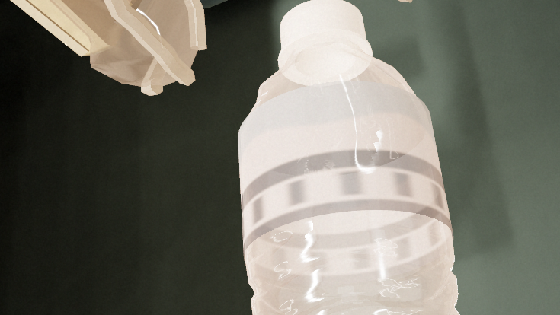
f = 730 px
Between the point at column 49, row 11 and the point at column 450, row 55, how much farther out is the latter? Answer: That's about 5.2 in.
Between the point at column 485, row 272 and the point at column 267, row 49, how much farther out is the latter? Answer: That's about 3.1 in.
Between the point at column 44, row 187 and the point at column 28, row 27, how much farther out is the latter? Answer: That's about 2.2 in.
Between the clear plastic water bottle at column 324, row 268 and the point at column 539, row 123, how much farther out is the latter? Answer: That's about 2.1 in.
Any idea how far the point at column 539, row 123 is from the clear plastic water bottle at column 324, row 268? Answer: Looks like 3.9 in.
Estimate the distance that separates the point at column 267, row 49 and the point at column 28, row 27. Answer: approx 6.1 in
